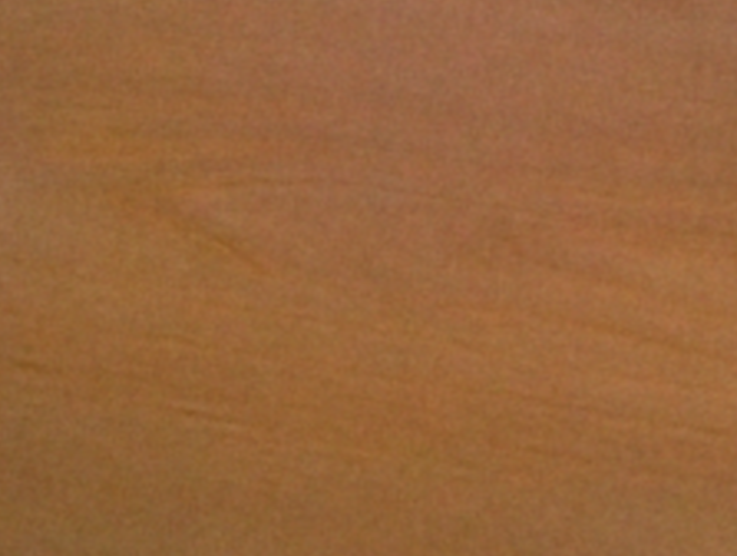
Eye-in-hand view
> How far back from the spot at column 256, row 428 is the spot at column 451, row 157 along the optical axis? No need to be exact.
2 in
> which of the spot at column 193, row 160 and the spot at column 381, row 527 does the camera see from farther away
the spot at column 193, row 160
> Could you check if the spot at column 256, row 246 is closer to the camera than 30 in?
yes
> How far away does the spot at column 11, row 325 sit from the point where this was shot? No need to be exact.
12 in
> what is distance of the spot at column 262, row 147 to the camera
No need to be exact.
13 in
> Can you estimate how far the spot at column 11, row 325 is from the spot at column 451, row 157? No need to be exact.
4 in
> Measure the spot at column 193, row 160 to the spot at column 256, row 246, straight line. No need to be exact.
1 in
